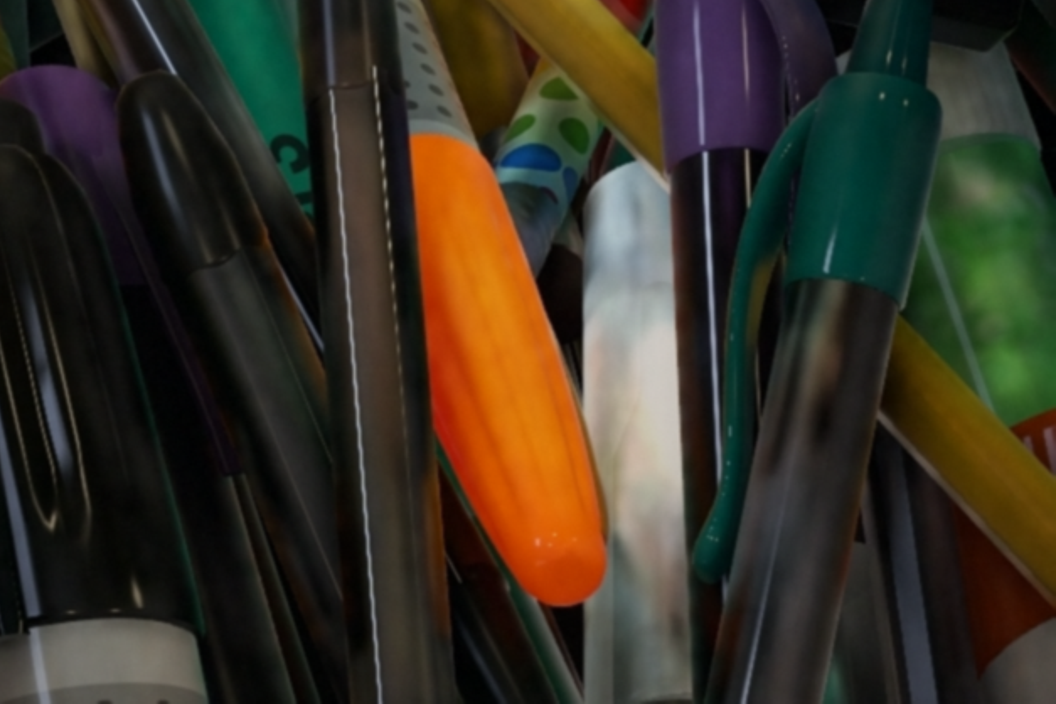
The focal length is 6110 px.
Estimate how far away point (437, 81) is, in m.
0.514
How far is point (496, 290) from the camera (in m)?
0.489
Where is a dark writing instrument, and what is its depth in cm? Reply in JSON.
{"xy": [256, 384], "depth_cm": 47.6}
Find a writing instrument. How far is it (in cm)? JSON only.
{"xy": [817, 423], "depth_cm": 47.1}
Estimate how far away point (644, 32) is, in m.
0.545
